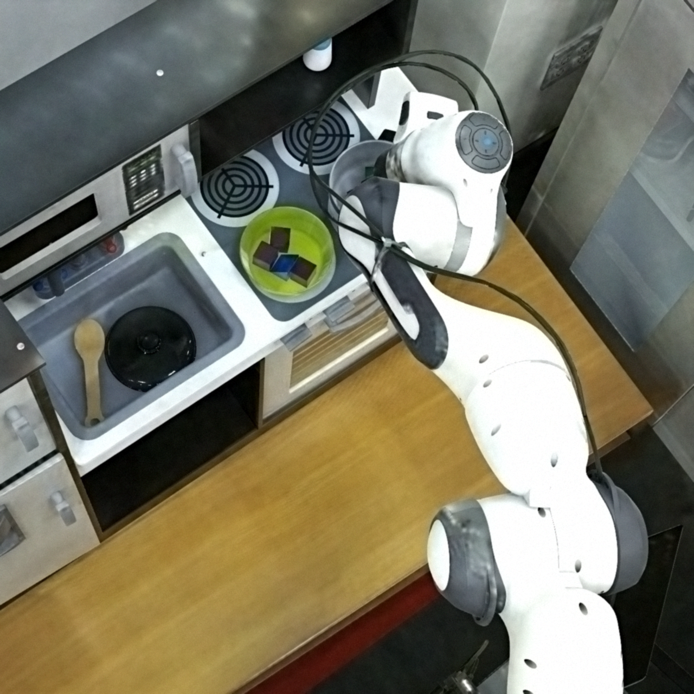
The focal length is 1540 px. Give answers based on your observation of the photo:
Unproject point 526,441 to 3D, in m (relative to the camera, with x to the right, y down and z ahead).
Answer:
(0.169, 0.089, 1.456)

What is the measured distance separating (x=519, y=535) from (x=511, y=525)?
13 millimetres

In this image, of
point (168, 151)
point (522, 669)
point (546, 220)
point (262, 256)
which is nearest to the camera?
point (522, 669)

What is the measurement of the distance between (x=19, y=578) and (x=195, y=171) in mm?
780

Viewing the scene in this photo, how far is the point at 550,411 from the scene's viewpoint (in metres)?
1.469

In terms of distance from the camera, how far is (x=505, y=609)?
146.4cm

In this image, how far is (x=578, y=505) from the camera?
148.7cm

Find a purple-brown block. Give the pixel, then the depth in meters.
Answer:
(304, 276), 1.967 meters

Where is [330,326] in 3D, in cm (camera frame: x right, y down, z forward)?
(-2.3, -2.8, 210.9)

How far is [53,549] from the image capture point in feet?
7.128

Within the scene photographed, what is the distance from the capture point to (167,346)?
2008 millimetres

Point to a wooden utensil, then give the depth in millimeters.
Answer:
(90, 340), 2012 millimeters

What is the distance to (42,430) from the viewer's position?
5.672 ft

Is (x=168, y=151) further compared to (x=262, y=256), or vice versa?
(x=262, y=256)

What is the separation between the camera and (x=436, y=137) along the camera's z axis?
168.3cm

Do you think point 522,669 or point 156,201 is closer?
point 522,669

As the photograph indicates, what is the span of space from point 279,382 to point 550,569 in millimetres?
859

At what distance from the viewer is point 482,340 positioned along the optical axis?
153.4 cm

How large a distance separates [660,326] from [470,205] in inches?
39.62
